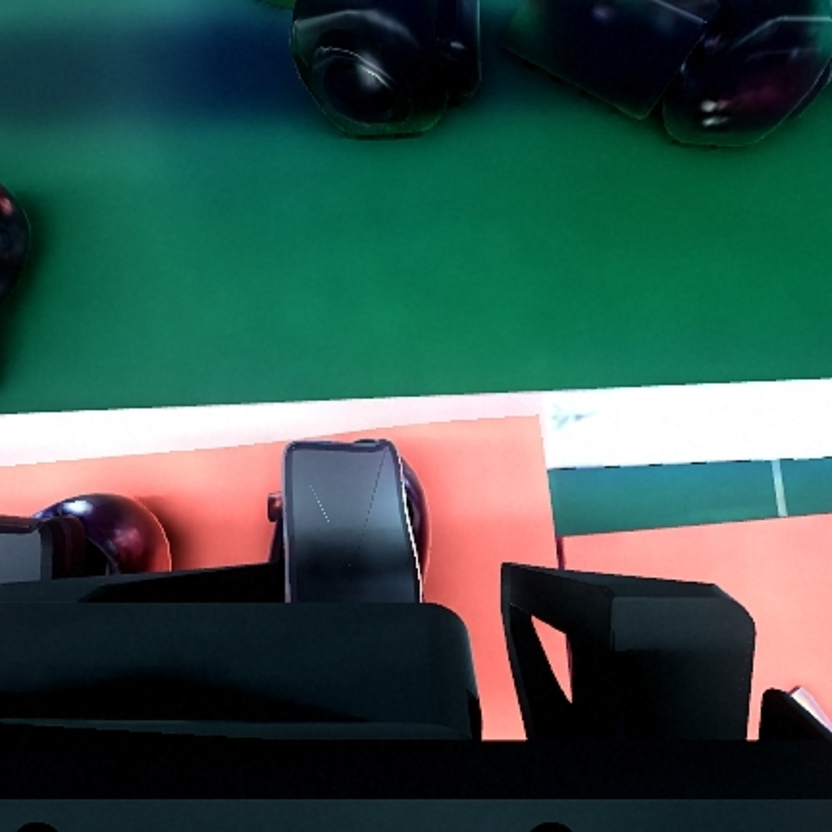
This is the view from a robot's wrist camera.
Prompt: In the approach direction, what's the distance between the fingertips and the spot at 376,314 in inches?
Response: 4.6 inches

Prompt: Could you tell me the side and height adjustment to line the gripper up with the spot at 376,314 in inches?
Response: left by 0.6 inches / up by 3.4 inches

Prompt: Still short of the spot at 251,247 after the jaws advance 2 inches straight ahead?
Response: yes

